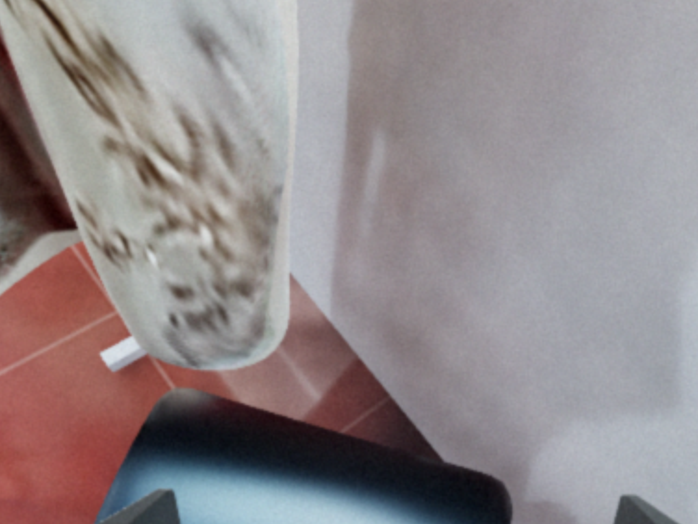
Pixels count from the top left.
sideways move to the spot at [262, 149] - Left by 9 centimeters
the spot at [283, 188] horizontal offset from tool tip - Left by 9 centimeters
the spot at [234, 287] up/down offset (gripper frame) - Down by 8 centimeters
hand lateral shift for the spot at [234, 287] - Left by 13 centimeters
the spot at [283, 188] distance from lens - 38 centimeters
